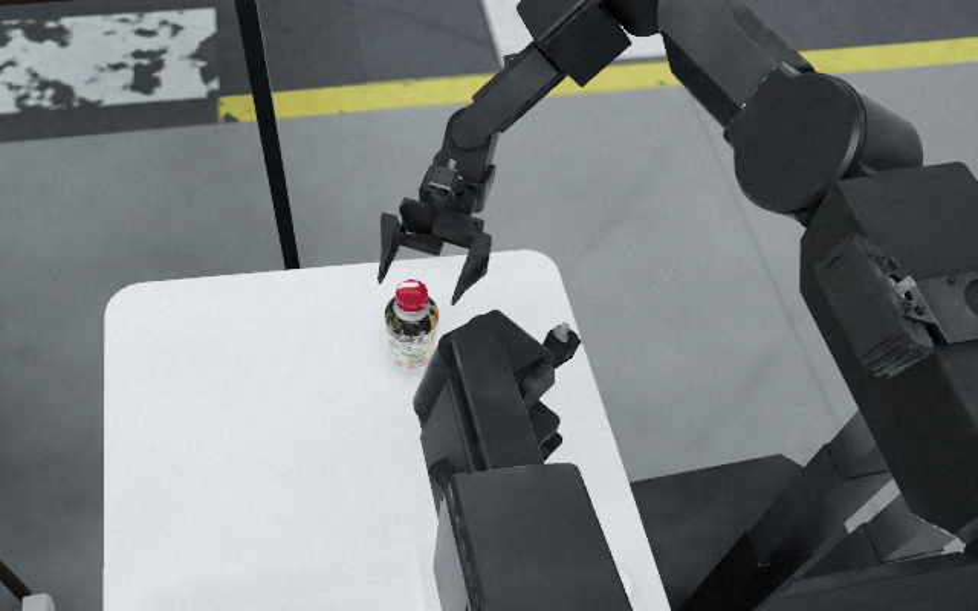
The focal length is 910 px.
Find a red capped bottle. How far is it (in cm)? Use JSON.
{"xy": [413, 345], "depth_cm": 109.9}
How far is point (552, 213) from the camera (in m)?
2.316
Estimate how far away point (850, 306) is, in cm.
59.5
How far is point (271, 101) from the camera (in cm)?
159.9
